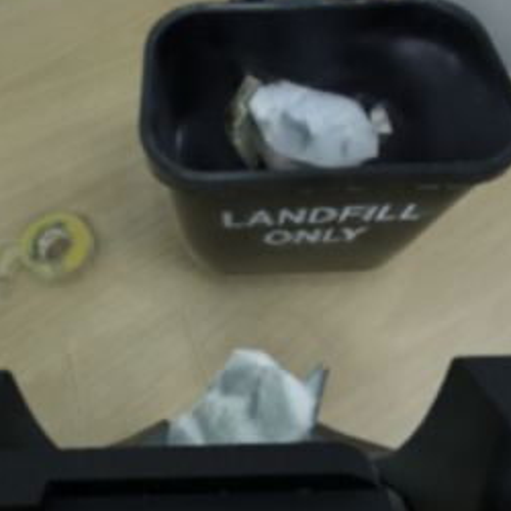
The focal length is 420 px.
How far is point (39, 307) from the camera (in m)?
0.328
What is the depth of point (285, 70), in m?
0.290
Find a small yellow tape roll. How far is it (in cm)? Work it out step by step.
Position in the image: (76, 236)
Opposite edges: (40, 279), (42, 218)
Size in pixels = sqrt((42 - 40)**2 + (279 - 218)**2) = 61 px
Actual size ~ 5.1 cm
Depth = focal length * actual size / size in pixels = 420 * 5.1 / 61 = 35.1 cm
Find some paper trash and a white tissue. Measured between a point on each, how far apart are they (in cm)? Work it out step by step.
Paper trash: pixel (236, 131), depth ~ 27.7 cm
White tissue: pixel (323, 135), depth ~ 27.7 cm
Difference across the image ~ 5.8 cm
Depth difference = 27.7 - 27.7 = 0.0 cm
Straight-line distance = sqrt(difference across the image**2 + depth difference**2) = sqrt(5.8**2 + 0.0**2) = 5.8 cm
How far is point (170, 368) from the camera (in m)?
0.306
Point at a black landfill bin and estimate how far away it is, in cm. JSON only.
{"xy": [334, 225], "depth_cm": 24.6}
